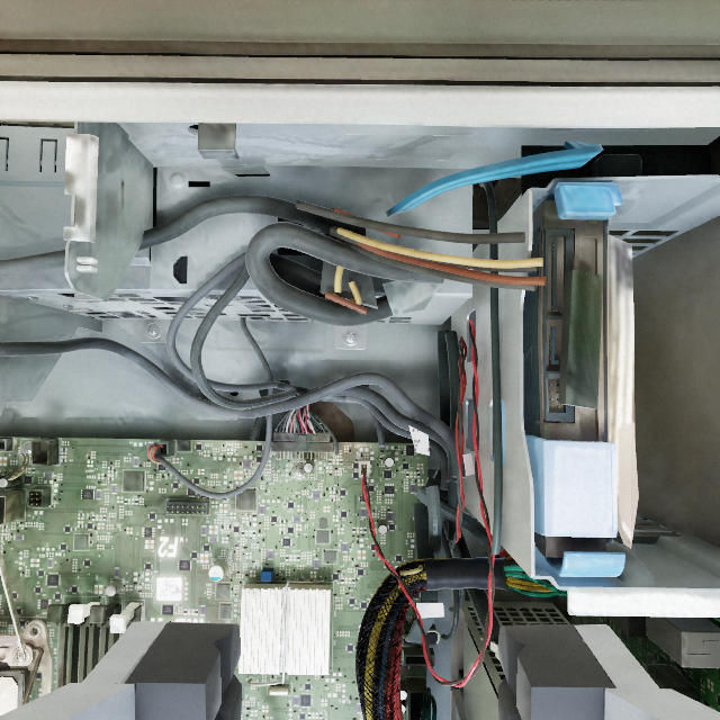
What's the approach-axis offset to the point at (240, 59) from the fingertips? 75 millimetres
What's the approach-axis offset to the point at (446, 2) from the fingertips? 81 millimetres
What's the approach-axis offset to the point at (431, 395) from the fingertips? 226 millimetres
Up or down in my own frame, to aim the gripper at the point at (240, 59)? Up
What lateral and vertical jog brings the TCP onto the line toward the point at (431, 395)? 31 millimetres to the right / 15 millimetres up
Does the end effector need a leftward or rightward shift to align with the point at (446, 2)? Right
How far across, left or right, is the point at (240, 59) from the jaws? 35 millimetres to the left
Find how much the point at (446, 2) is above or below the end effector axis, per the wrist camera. 139 millimetres up
